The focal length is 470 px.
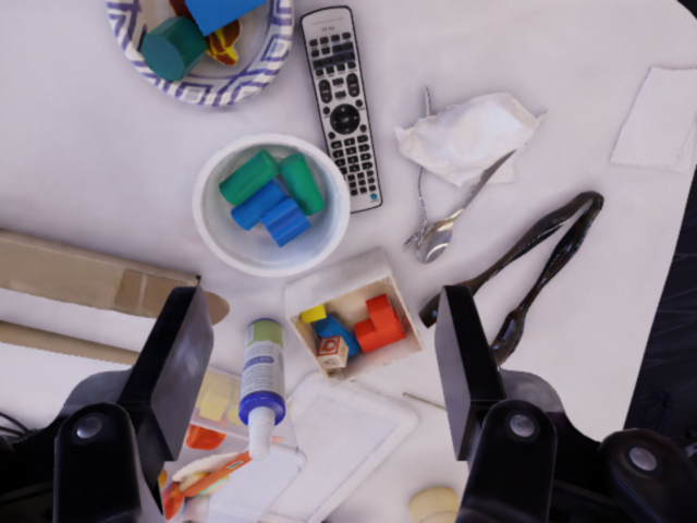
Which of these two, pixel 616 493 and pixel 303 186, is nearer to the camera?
pixel 616 493

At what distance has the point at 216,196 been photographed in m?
0.487

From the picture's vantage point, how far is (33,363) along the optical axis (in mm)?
594

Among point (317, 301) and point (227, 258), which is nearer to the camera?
point (227, 258)

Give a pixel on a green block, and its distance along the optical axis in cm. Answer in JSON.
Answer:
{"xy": [166, 40], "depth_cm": 37.9}

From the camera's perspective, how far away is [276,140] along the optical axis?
1.412ft

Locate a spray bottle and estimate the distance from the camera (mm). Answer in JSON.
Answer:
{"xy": [270, 375], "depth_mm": 517}

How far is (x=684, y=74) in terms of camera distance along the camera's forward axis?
0.508 m

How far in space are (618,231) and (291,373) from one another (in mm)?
480

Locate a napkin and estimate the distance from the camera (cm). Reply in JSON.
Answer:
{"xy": [461, 142], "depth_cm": 47.7}

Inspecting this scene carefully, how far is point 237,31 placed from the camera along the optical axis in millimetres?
417

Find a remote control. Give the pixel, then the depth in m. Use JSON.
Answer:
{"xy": [345, 114], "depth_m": 0.465}

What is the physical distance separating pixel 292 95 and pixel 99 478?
445 mm

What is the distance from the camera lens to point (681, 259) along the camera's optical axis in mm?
1638

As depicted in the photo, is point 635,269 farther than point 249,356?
Yes

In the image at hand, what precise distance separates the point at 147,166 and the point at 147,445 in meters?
0.452

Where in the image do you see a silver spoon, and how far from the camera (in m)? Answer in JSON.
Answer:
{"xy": [442, 231], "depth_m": 0.572}

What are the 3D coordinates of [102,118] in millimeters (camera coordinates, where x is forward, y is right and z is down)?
(457, -241, -141)

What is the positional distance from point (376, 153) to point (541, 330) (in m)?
0.377

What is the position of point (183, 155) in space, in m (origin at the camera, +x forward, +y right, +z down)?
(0.486, -0.172, -0.111)

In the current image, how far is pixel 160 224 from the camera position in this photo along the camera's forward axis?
0.522 metres

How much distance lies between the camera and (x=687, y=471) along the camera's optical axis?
0.075 meters
